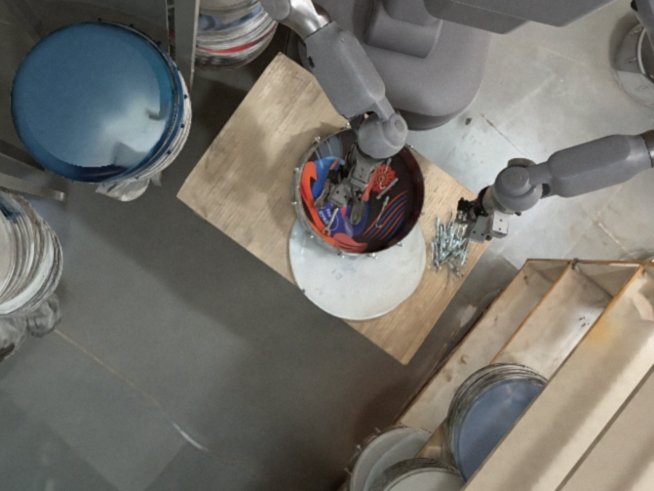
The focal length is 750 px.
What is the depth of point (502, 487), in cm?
172.6
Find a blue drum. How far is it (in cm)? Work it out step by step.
Position in the image: (111, 110)
Edges: (79, 22), (117, 182)
Span in the image = √((117 − 79)² + (182 − 22)²) = 164 px
Real span ≈ 36.7 cm
Depth = focal length × real span / span in the image = 750 × 36.7 / 164 = 167.8 cm
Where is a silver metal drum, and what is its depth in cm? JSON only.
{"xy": [353, 239], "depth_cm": 191.4}
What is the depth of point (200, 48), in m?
2.00
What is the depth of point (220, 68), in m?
2.07
